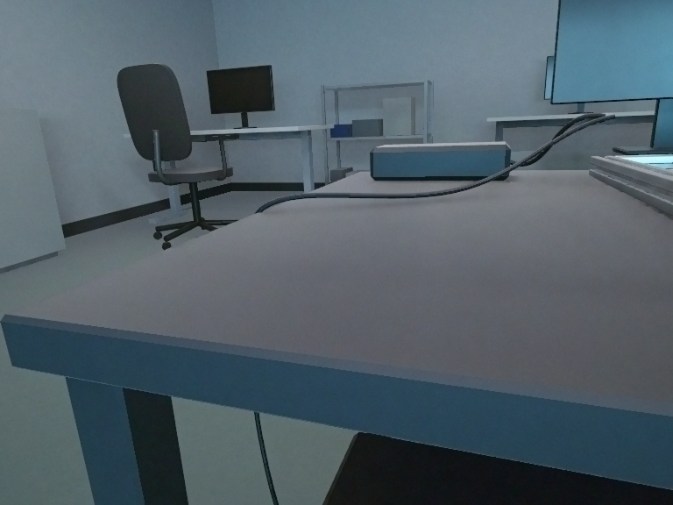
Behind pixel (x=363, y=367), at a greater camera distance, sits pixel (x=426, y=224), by 6.2 inches.
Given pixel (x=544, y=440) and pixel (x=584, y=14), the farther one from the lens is pixel (x=584, y=14).
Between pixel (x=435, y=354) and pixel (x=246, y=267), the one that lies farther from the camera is pixel (x=246, y=267).
